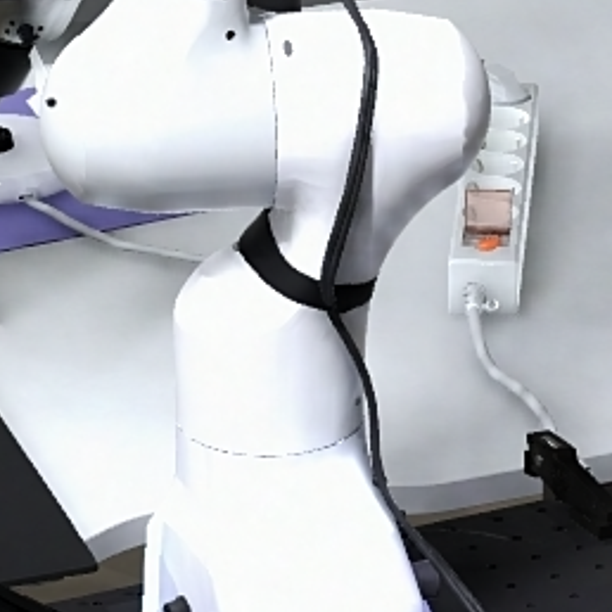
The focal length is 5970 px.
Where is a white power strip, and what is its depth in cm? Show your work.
Pixel: (499, 269)
Edges: (458, 194), (528, 202)
Size in the image = sqrt((528 - 458)^2 + (202 - 194)^2) = 70 px
Real size: about 5.0 cm
Depth = focal length * real size / size in the image = 5970 * 5.0 / 70 = 426.4 cm
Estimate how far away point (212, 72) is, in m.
3.352
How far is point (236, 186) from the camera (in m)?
3.372
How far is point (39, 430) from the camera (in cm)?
394.8
